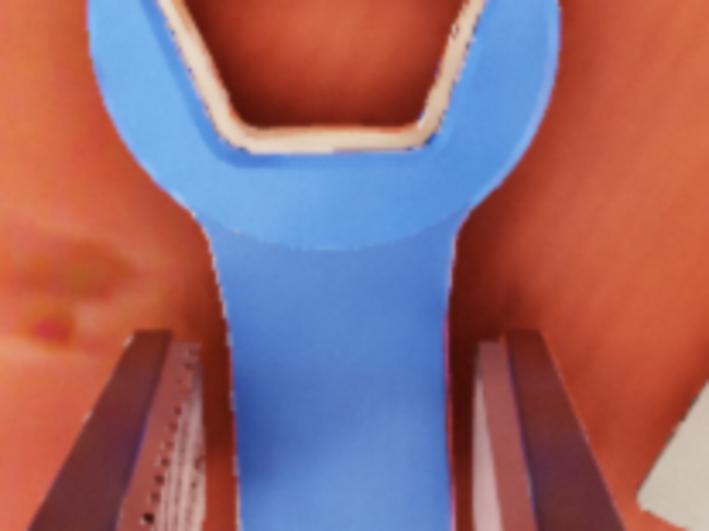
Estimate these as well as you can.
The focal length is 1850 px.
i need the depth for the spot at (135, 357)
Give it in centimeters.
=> 20.1 cm
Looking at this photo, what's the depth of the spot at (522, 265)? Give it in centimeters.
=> 21.0 cm
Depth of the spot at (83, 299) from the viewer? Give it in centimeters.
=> 21.6 cm
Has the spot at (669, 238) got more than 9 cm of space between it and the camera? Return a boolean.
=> true
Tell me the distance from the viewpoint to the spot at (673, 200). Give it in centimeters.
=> 20.6 cm
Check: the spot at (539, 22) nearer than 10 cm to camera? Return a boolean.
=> false
